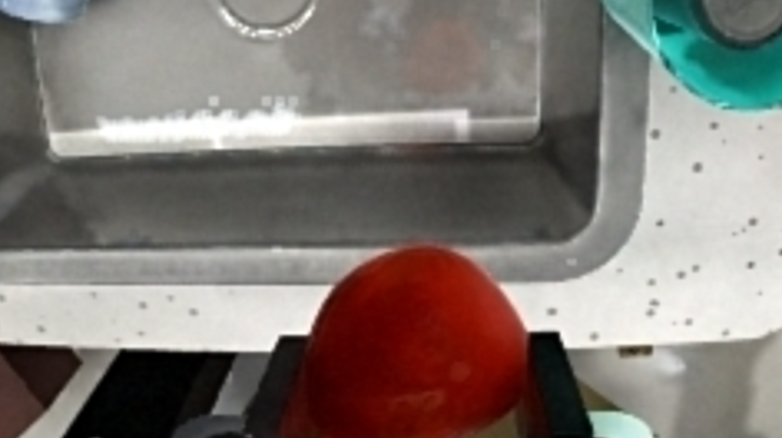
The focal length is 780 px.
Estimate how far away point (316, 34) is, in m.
0.283
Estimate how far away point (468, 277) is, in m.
0.139
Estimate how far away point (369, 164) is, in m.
0.288
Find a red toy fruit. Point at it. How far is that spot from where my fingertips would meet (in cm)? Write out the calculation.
Where the fingertips would meet: at (415, 378), depth ≈ 15.8 cm
Red toy fruit: at (376, 343), depth ≈ 13.1 cm
Ahead = object depth - fingertip depth = 13.1 - 15.8 = -2.7 cm
Right of the fingertips ≈ -0.6 cm
Down from the fingertips ≈ -1.2 cm
Total distance = sqrt(ahead^2 + right^2 + down^2) = sqrt((-2.7)^2 + (-0.6)^2 + (-1.2)^2) = 3.0 cm
